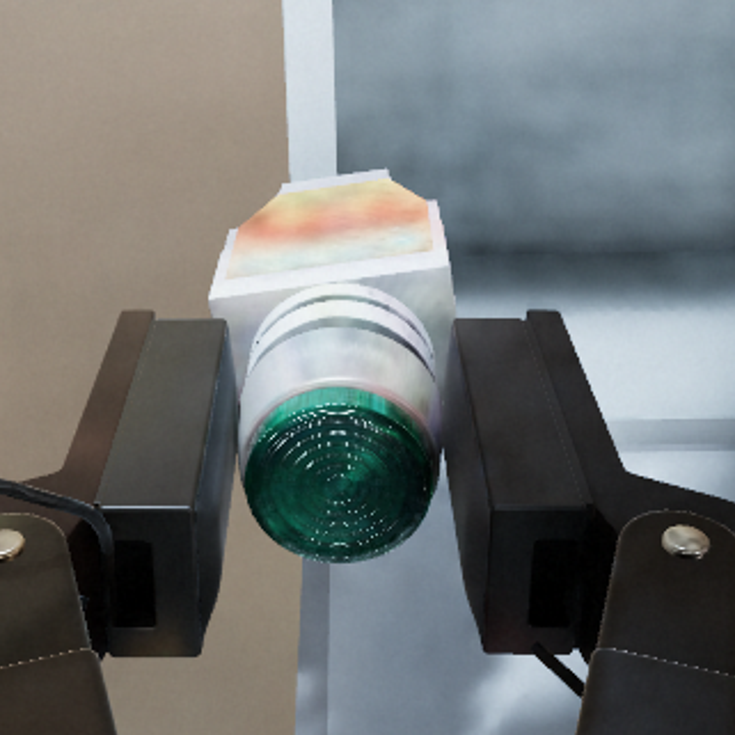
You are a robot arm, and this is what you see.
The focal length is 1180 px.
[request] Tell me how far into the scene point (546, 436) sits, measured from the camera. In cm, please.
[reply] 13.8 cm
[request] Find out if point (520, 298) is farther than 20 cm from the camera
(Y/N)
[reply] Y
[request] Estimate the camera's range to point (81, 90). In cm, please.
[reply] 35.4 cm
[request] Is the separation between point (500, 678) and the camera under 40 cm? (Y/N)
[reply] Y
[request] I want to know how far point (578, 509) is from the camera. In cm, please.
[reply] 12.6 cm
